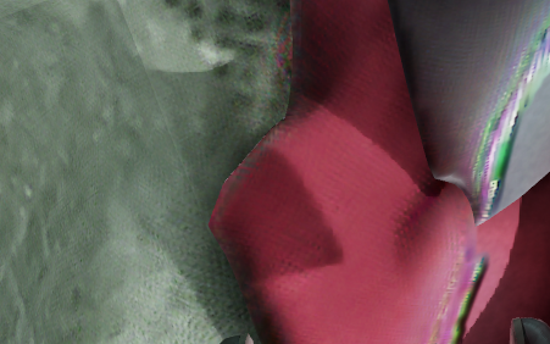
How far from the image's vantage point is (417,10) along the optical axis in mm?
88

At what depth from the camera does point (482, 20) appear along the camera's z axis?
0.288 feet

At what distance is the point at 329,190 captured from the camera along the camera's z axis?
0.389ft

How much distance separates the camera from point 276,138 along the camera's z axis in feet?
0.39

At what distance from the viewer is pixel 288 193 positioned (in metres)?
0.12

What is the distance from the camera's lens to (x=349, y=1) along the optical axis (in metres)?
0.12

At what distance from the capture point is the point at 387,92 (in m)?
0.12

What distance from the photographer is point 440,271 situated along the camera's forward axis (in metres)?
0.12

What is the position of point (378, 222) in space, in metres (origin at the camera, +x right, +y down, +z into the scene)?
(0.016, 0.008, 0.118)

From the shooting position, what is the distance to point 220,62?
12.7 cm

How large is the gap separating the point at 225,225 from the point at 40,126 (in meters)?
0.05

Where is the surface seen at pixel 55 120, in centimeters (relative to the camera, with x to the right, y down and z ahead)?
(-3.8, -1.0, 14.7)

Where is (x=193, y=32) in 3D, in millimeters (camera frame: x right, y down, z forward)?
(-13, -22, 126)
